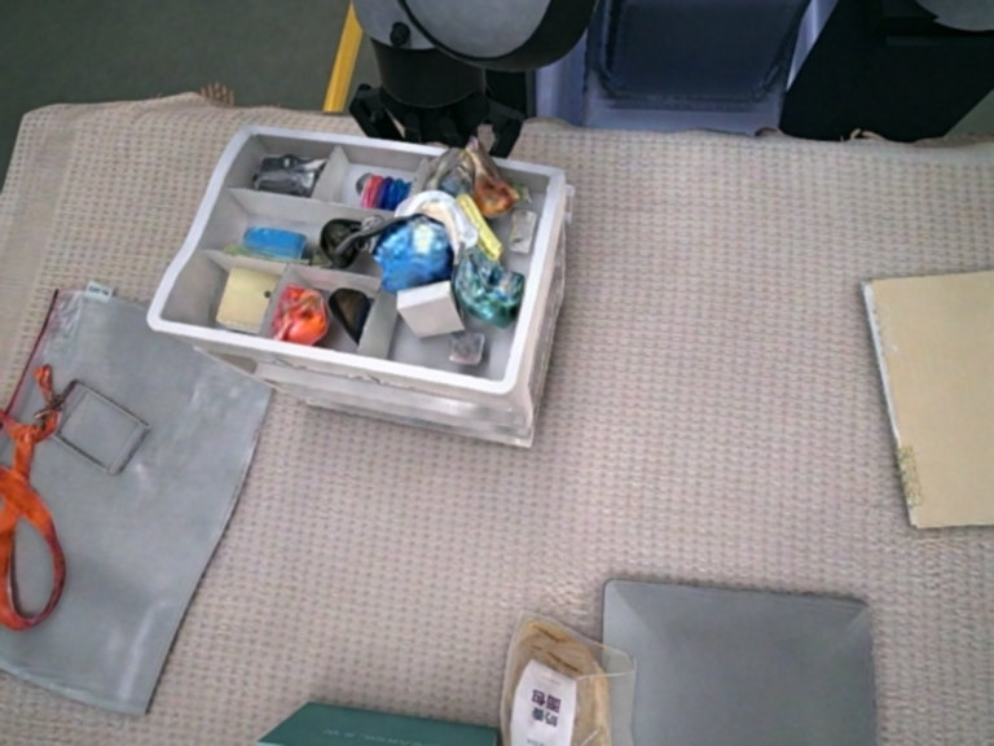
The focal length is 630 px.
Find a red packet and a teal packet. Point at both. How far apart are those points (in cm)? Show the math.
Red packet: pixel (308, 310), depth ~ 35.9 cm
Teal packet: pixel (492, 288), depth ~ 35.3 cm
Difference across the image ~ 10.5 cm
Depth difference = 35.9 - 35.3 = 0.6 cm
Straight-line distance = sqrt(difference across the image**2 + depth difference**2) = sqrt(10.5**2 + 0.6**2) = 10.5 cm
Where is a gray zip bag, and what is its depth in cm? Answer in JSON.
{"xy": [91, 649], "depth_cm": 54.5}
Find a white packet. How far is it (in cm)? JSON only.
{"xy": [448, 214], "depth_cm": 34.6}
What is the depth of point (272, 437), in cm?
58.3
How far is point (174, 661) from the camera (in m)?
0.544
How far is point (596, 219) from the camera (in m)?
0.605
